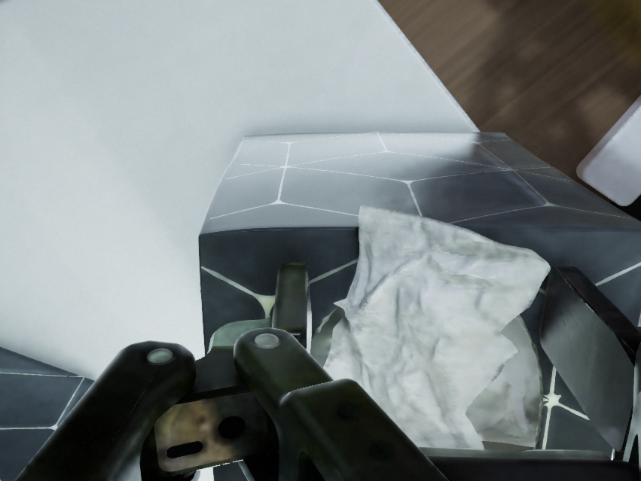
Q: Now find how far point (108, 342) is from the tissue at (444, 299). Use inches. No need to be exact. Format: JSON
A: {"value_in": 9}
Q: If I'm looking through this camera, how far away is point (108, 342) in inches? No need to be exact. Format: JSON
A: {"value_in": 13}
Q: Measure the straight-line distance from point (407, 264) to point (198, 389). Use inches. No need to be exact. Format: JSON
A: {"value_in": 2}
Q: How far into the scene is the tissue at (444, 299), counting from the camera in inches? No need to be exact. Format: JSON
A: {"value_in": 6}
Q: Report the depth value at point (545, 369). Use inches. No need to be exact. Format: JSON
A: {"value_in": 7}
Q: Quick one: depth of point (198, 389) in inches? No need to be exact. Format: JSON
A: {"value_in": 4}
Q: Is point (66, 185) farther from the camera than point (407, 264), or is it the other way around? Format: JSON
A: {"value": "point (66, 185)"}
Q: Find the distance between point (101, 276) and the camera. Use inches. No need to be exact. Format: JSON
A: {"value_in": 12}
